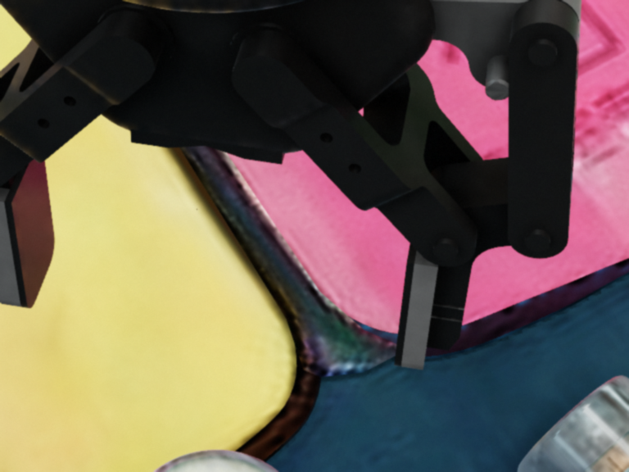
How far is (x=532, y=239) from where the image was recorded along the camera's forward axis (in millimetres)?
295

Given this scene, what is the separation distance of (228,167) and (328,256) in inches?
2.09

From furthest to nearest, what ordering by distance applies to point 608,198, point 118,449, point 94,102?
point 608,198 > point 118,449 > point 94,102

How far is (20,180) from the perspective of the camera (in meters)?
0.321

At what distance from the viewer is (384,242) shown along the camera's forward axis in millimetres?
560

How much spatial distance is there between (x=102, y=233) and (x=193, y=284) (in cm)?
4.0

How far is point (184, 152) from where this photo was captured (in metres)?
0.572

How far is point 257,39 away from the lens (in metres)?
0.268

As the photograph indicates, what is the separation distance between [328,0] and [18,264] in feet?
0.352

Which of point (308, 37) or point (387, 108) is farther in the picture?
point (387, 108)

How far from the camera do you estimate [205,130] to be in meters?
0.292

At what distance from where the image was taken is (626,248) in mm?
563

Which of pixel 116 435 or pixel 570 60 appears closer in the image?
pixel 570 60

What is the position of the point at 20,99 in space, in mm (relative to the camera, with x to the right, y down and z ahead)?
(-57, -27, 289)

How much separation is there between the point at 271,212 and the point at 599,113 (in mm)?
138

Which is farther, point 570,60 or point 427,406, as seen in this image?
point 427,406

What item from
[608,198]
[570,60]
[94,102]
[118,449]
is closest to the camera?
[570,60]

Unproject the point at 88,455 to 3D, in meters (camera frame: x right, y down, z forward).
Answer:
(-0.079, 0.077, 0.519)

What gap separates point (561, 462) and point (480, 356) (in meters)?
0.072

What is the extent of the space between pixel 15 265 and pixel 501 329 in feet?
0.840

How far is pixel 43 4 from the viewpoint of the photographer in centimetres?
27.6

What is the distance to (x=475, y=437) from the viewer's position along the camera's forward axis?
1.743 feet

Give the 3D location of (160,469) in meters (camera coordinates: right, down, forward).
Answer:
(-0.044, 0.066, 0.421)
